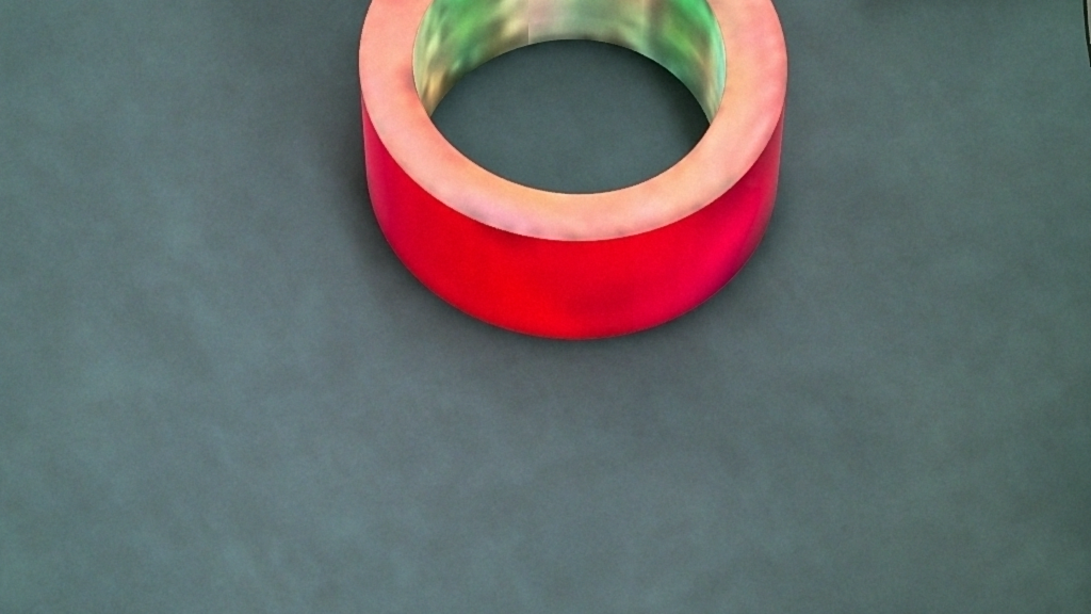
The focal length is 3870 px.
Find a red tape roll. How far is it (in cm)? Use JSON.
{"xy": [537, 261], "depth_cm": 90.1}
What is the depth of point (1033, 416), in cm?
92.2
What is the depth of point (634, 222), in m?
0.895
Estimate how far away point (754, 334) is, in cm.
93.2
